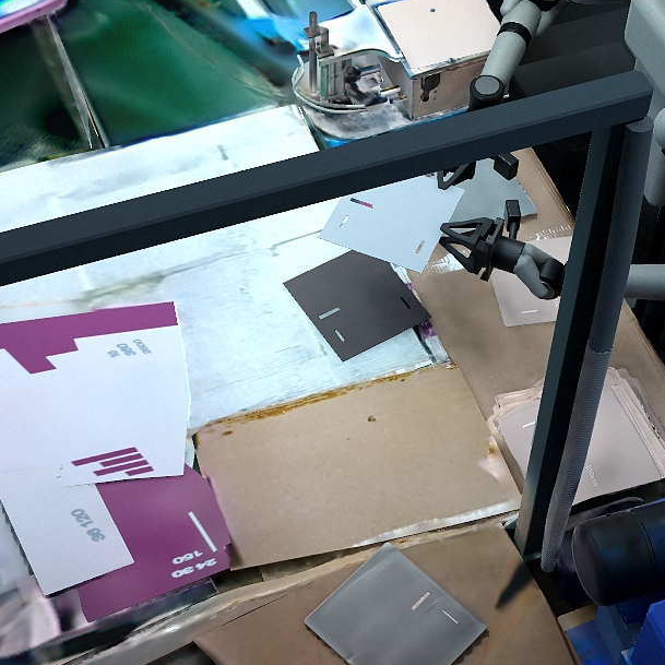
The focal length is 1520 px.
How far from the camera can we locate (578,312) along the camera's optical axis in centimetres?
194.5

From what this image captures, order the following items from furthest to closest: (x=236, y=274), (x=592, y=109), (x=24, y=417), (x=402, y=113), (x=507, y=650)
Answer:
(x=402, y=113) → (x=236, y=274) → (x=24, y=417) → (x=507, y=650) → (x=592, y=109)

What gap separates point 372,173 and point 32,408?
123.1cm

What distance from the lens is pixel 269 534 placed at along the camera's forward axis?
247.7 centimetres

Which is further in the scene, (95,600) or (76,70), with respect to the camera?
(76,70)

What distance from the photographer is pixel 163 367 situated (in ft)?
8.814

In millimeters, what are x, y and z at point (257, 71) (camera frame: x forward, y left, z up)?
(3160, 157, 544)

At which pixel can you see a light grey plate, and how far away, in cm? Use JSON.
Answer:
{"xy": [404, 206], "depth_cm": 265.2}

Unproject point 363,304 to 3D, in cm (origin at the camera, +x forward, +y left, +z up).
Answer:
(277.2, -5.6, 5.2)

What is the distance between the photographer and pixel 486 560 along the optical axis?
243.1 centimetres

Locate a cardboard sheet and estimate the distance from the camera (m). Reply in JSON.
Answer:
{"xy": [286, 485], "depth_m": 2.535}

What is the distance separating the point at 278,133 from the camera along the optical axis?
9.949 feet

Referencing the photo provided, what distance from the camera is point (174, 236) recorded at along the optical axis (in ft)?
5.080

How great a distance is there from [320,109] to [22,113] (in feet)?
2.013

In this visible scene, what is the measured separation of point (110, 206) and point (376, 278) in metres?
1.311

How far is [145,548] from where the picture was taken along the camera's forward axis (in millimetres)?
2468

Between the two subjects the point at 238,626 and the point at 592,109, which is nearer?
the point at 592,109

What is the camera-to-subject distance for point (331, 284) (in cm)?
279.9

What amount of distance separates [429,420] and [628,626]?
504 mm
